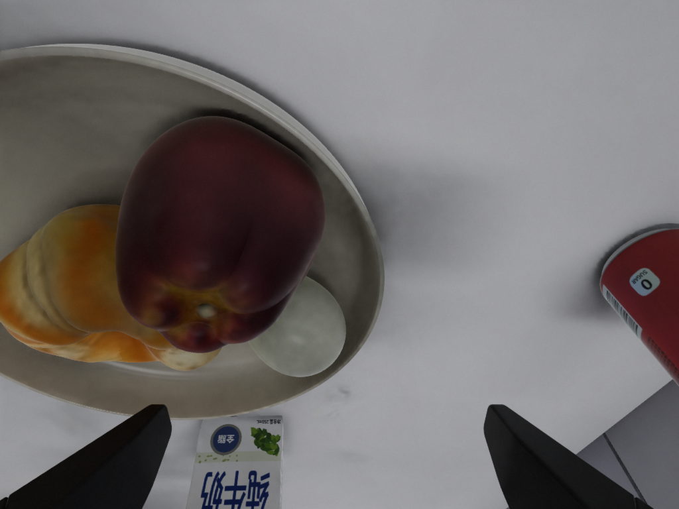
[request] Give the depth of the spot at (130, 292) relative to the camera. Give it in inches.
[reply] Depth: 4.2 in.
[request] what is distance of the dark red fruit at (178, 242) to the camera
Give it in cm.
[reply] 10.0 cm.
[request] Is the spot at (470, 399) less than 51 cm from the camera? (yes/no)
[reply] yes
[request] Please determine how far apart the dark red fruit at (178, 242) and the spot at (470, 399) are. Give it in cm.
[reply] It comes to 28.8 cm.
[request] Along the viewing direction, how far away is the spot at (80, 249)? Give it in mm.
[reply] That's 151 mm.
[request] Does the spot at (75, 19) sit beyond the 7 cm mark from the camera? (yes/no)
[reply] yes
